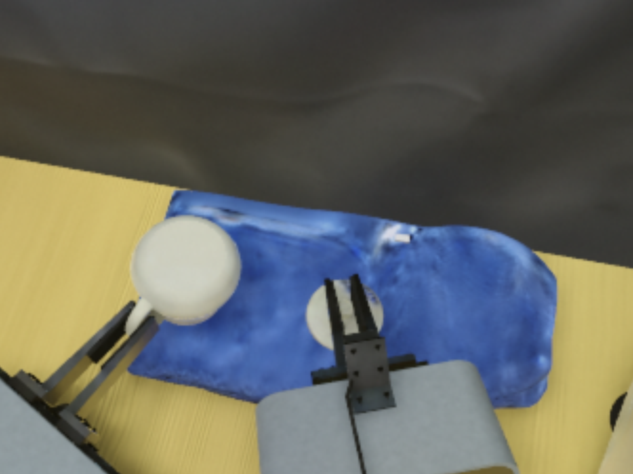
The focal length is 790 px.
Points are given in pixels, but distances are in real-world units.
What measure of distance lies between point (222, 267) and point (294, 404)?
5.43 inches

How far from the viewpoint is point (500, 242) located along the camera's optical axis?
2.320 feet

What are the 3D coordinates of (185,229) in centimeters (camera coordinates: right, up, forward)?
(-10.2, 0.6, 62.0)

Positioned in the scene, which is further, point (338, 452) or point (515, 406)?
point (515, 406)

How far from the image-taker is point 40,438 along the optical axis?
56.8 centimetres

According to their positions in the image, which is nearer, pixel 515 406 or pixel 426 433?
pixel 426 433

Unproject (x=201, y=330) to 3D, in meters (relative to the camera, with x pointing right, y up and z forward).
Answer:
(-0.100, -0.081, 0.694)

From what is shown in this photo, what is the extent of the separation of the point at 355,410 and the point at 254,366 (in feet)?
0.64

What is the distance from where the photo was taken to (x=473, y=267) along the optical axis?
0.70 metres

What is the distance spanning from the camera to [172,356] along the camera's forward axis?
0.68m

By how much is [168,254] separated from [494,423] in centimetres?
27.2

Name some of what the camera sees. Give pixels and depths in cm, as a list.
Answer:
- white teapot (170, 276): 60.1 cm

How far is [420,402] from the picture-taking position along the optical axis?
0.51 m

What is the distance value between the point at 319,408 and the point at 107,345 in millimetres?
194

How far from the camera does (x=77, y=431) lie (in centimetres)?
57.5

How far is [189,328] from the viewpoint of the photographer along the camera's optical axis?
69.2cm

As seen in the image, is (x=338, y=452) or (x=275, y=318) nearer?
(x=338, y=452)

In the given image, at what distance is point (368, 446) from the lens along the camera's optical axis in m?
0.49
